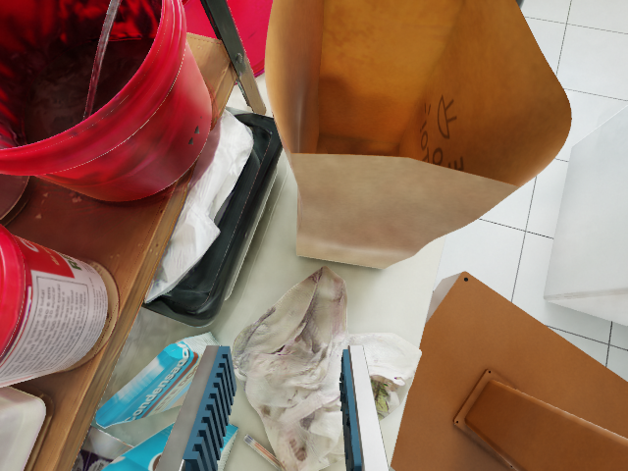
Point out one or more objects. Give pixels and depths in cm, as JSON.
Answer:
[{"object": "brown paper bag", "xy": [375, 144], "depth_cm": 46.6}, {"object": "long metal utensil", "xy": [102, 45], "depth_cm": 26.3}, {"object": "pen", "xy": [268, 454], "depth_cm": 38.2}]

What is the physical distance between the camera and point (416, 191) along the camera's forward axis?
20.1 centimetres

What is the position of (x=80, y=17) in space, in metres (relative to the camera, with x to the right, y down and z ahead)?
(-0.223, -0.209, 0.315)

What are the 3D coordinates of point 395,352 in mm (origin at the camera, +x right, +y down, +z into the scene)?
(88, 126, 353)

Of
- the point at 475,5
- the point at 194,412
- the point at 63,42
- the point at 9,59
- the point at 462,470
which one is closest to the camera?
the point at 194,412

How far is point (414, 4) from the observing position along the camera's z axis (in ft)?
0.83

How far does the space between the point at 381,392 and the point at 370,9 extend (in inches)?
14.40

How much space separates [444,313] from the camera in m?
0.95

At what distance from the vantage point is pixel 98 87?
1.061 ft

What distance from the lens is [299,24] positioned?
0.25 m

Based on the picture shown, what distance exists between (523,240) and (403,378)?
3.689 ft

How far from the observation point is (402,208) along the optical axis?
22.9 cm

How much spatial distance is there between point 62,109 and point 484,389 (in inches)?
41.04

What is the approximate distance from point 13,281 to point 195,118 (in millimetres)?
183

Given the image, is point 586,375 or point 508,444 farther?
point 586,375

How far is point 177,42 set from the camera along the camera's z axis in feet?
0.76

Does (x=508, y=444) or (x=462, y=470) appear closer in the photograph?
(x=508, y=444)

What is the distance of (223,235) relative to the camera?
1.271ft
